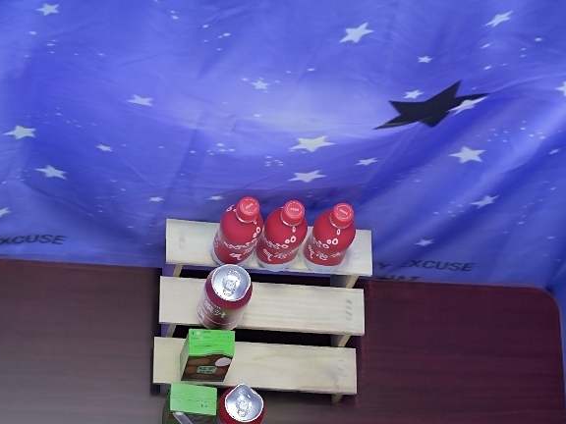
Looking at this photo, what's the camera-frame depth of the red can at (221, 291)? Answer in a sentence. The camera is 3.06 m from the red can at (221, 291).
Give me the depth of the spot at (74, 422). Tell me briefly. 3.18 m, roughly.
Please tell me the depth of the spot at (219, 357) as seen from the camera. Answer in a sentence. The camera is 3.10 m from the spot at (219, 357).
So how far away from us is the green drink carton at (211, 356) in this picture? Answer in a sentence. It's about 3.10 m away.
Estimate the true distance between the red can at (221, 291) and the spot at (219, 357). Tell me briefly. Around 0.10 m.
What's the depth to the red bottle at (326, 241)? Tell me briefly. Roughly 3.05 m.
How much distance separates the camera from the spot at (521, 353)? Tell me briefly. Maybe 3.35 m.
